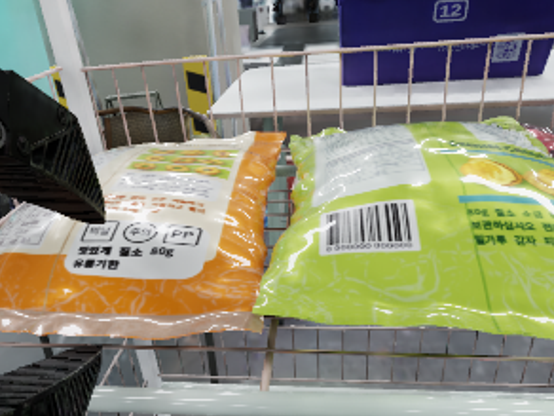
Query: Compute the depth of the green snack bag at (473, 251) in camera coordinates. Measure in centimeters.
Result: about 18.1 cm
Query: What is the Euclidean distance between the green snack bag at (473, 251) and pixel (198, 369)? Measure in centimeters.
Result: about 130.1 cm
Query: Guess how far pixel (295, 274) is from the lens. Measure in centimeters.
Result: about 18.5 cm
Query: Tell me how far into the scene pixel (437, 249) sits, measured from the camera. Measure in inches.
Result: about 7.2 in
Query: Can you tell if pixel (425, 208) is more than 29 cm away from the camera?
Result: no
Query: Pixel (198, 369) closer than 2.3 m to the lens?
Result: yes
